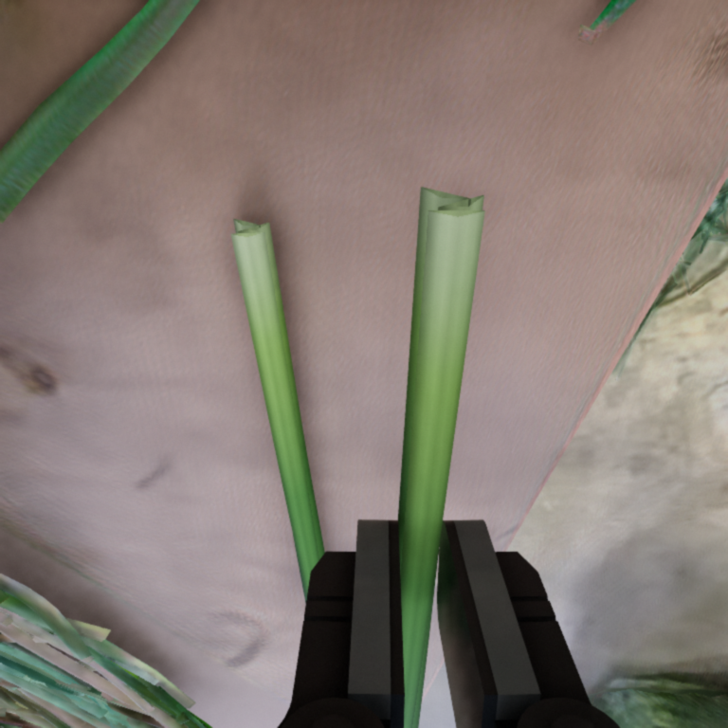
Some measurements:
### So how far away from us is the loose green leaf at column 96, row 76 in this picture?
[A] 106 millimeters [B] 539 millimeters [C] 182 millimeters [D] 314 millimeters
A

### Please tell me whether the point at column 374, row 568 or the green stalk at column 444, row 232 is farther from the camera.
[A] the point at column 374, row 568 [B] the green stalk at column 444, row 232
A

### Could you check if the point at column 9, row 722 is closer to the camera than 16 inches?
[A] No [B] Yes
B

